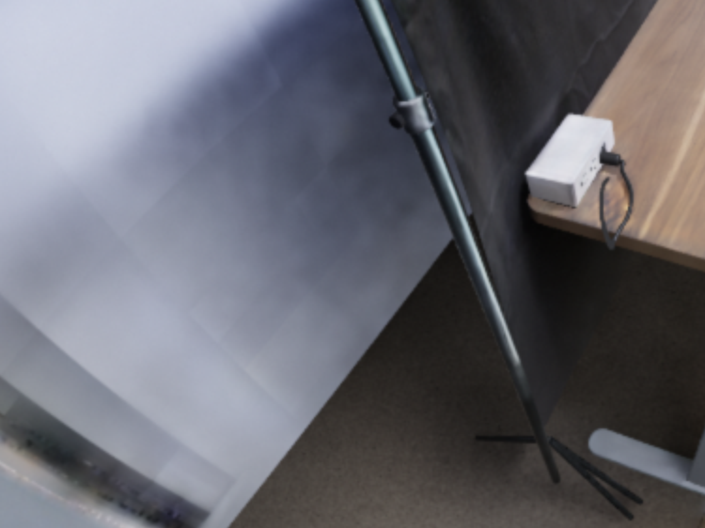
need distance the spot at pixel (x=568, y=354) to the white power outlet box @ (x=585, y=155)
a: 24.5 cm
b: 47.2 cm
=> b
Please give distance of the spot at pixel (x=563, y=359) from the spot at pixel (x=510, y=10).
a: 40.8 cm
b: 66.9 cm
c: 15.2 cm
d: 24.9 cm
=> b
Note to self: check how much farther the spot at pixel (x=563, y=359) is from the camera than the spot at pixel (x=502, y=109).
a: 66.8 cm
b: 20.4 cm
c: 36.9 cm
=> c
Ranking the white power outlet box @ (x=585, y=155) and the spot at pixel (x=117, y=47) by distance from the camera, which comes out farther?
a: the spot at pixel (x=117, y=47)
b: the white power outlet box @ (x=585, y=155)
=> a
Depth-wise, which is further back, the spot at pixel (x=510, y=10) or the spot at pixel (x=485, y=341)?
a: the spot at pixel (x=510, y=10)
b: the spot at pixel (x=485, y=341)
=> b
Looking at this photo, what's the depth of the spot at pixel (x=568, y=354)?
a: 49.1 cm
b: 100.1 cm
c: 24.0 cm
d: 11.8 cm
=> b
